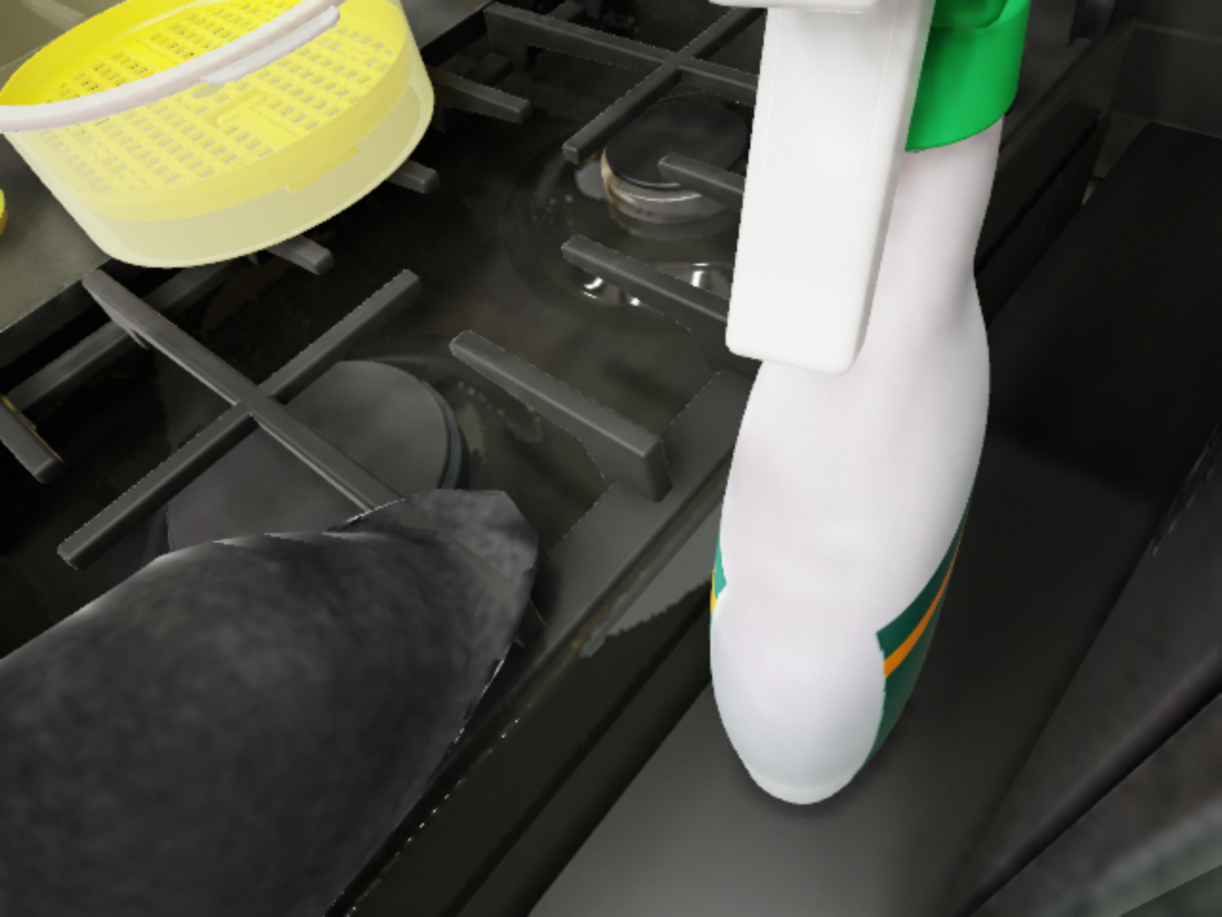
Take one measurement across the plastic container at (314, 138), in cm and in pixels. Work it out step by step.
Actual size ≈ 14.6 cm
Edges: (59, 202), (427, 75)
Size in the image = √((427 - 59)² + (202 - 75)²) = 389 px
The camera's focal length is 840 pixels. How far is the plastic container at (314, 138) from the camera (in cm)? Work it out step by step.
Distance from the camera = focal length · actual size / size in the image = 840 · 14.6 / 389 = 31.5 cm
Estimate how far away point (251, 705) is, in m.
0.166
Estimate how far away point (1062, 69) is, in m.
0.356
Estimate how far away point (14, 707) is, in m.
0.150
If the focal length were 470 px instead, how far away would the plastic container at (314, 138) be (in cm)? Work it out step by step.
Distance from the camera = focal length · actual size / size in the image = 470 · 14.6 / 389 = 17.6 cm
